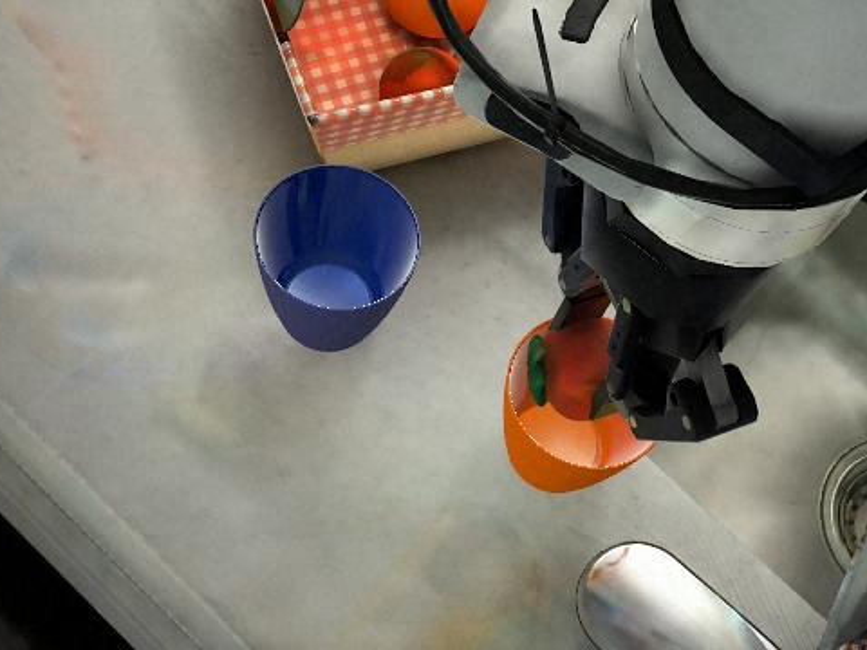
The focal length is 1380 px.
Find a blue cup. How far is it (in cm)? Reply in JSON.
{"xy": [327, 233], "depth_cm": 69.2}
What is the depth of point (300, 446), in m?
0.670
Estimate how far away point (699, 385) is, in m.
0.499
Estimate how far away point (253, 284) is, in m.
0.700
